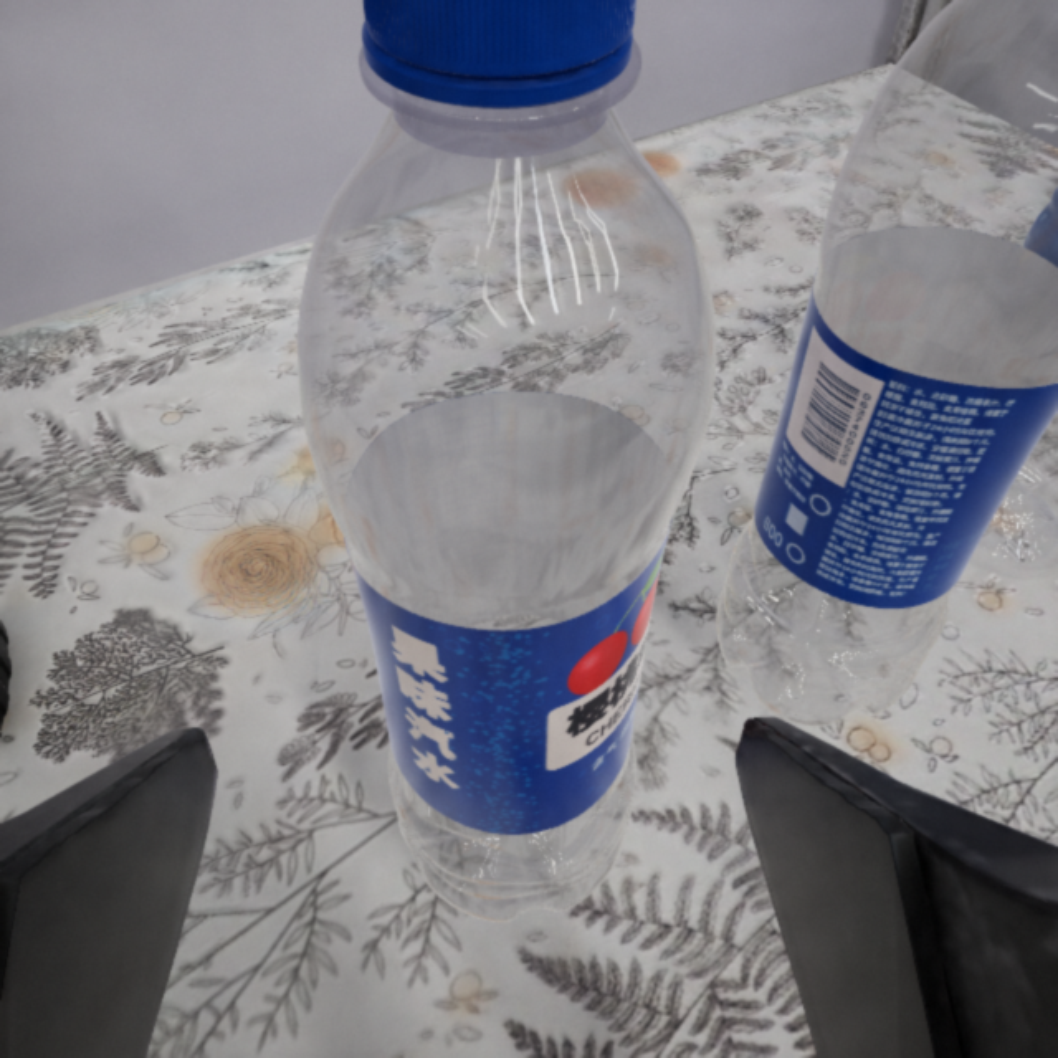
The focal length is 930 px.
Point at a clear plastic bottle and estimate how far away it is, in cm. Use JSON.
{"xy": [462, 473], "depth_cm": 11.7}
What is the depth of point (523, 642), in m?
0.151
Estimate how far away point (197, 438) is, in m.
0.377
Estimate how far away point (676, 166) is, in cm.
52.1
